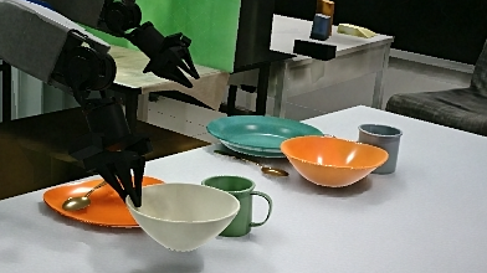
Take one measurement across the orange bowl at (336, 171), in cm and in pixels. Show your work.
Actual span ≈ 16.7 cm
Edge pixels: (284, 154), (373, 169)
Span in pixels = √((373 − 284)² + (169 − 154)²) = 90 px
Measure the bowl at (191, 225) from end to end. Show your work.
Actual span ≈ 14.5 cm
Edge pixels: (134, 217), (234, 217)
Span in pixels = 234 − 134 = 100 px
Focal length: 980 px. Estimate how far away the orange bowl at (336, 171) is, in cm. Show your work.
Depth = focal length × actual span ÷ span in pixels = 980 × 16.7 ÷ 90 = 181.8 cm
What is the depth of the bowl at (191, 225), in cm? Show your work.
Depth = focal length × actual span ÷ span in pixels = 980 × 14.5 ÷ 100 = 142.1 cm
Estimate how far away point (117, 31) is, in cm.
212.9
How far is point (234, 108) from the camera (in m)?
3.029
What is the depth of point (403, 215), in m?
1.746
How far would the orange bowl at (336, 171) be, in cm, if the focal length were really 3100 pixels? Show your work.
Depth = focal length × actual span ÷ span in pixels = 3100 × 16.7 ÷ 90 = 575.2 cm
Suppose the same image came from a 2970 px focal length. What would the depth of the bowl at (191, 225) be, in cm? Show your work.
Depth = focal length × actual span ÷ span in pixels = 2970 × 14.5 ÷ 100 = 430.6 cm
